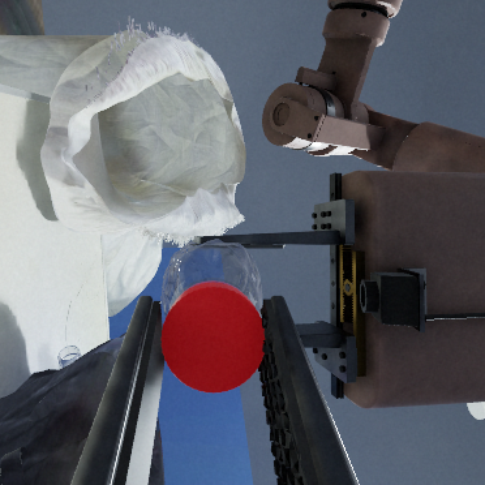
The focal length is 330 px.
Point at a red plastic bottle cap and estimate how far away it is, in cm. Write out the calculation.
Location: (215, 355)
Edge pixels: (213, 281), (213, 393)
Size in the image = 393 - 281 = 112 px
Real size: about 3.1 cm
Distance from the camera = focal length * real size / size in the image = 330 * 3.1 / 112 = 9.1 cm
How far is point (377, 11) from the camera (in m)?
0.337
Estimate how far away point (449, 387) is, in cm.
19.6
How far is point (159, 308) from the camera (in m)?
0.096
